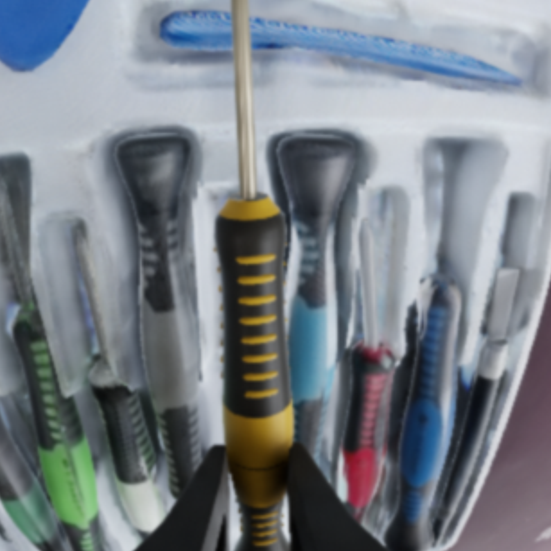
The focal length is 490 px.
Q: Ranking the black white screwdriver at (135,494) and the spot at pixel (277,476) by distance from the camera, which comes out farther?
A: black white screwdriver at (135,494)
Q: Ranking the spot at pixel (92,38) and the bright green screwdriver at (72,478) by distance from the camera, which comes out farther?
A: bright green screwdriver at (72,478)
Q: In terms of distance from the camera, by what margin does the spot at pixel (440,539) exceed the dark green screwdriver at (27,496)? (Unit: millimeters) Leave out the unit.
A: 47
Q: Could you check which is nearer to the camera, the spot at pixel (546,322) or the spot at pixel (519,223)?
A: spot at pixel (519,223)
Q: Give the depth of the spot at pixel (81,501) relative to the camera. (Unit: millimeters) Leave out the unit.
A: 119
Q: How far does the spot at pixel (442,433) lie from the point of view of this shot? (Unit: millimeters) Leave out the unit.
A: 135
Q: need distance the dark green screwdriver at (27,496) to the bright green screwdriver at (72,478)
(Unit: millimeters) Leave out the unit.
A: 24
